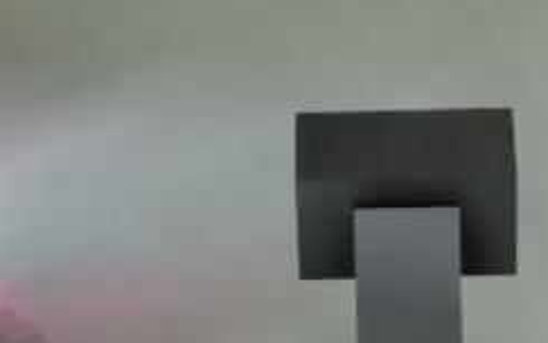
> the depth at the point at (413, 229) (centimetres)?
76.5 cm
> How far do you reckon the point at (219, 276) is from the point at (66, 335) (centimetres)?
4.1 cm
> Find the real distance, not the image one, between the point at (413, 229) and the point at (485, 319). Measure in centimetres.
19.4 cm
> Checking: how far is the point at (413, 37) from the point at (77, 150) (centimetres)?
9.0 cm
> How far does the camera sit from the point at (77, 150) (centimetres)?
98.8 cm
> How far does the camera sit from the point at (413, 37) (centimetres)?
100.9 cm
